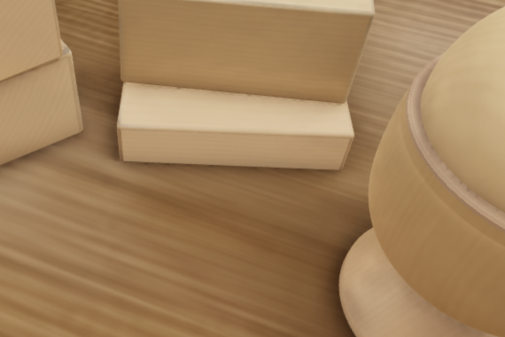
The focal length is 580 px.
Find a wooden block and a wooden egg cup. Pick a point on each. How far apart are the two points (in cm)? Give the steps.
Wooden block: pixel (233, 37), depth ≈ 14.3 cm
Wooden egg cup: pixel (416, 276), depth ≈ 9.5 cm
Gap across the image ≈ 5.5 cm
Depth gap = 14.3 - 9.5 = 4.8 cm
Total distance = √(gap across the image² + depth gap²) = √(5.5² + 4.8²) = 7.3 cm
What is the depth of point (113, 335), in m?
0.13
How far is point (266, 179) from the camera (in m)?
0.16
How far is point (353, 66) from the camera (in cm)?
14.4
